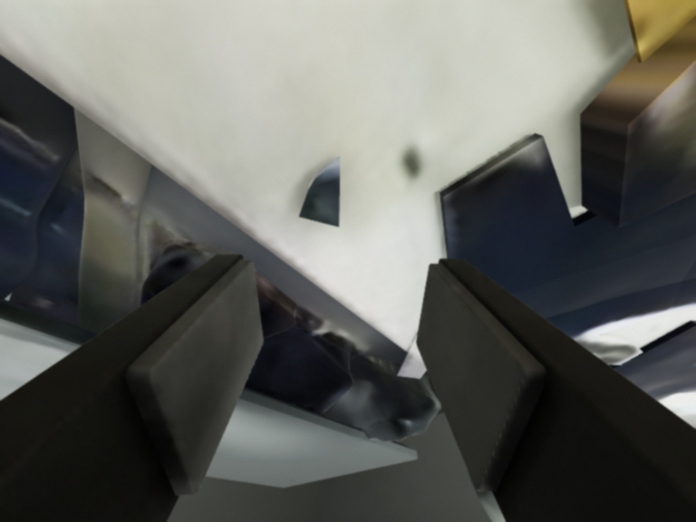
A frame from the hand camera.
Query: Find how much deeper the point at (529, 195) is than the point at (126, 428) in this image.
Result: around 7.4cm
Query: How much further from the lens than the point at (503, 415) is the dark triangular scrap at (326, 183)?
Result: around 6.5cm
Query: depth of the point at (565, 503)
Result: around 2.8cm
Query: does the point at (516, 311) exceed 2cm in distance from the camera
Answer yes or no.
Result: yes
